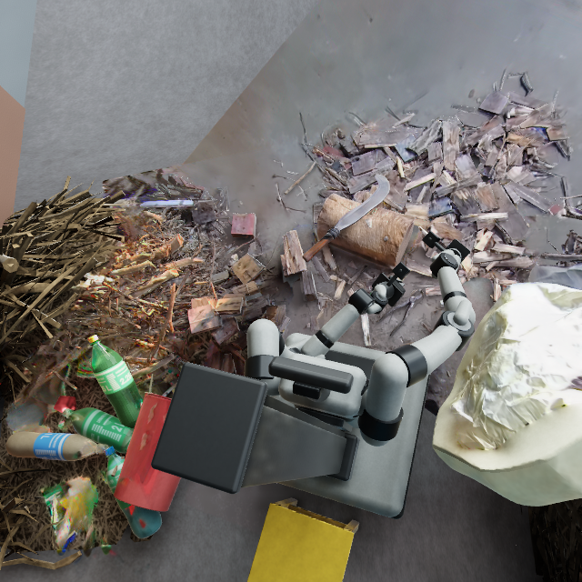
How far does the surface at column 487, row 146 lie from the point of view of this shot?
A: 4.06 metres
B: 1.94 metres
Answer: B
How far does the surface at column 345, row 325 lie from the point of view of this shot?
A: 3.05 metres
B: 1.53 metres
Answer: B
How far does the surface at column 129, row 207 lie from the point of view of this shot?
A: 1.50 metres
B: 2.15 metres
Answer: B
How far does the surface at column 266, row 488 lie from the point of view of this shot?
A: 1.73 metres
B: 2.44 metres
Answer: A
